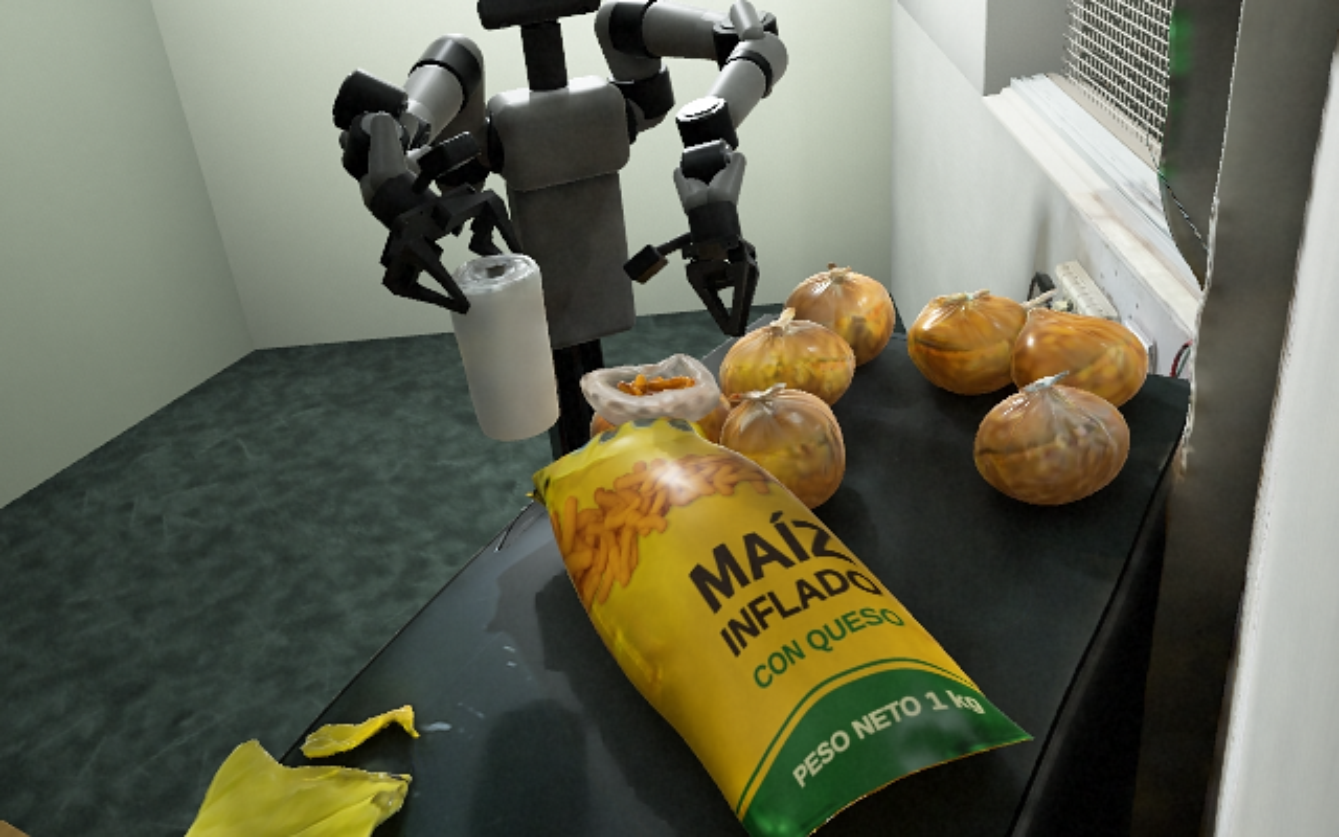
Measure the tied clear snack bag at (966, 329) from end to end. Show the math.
Real span ~ 12.9 cm
Edge pixels: (952, 391), (976, 290)
Span in the image = sqrt((976 - 952)**2 + (391 - 290)**2) = 104 px
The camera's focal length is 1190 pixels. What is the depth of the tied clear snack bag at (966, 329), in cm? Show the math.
Distance = focal length * real span / span in the image = 1190 * 12.9 / 104 = 147.6 cm
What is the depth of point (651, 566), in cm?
109.3
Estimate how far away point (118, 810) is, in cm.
243.5
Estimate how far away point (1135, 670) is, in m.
1.519
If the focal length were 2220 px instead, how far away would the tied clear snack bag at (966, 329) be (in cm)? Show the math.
Distance = focal length * real span / span in the image = 2220 * 12.9 / 104 = 275.4 cm
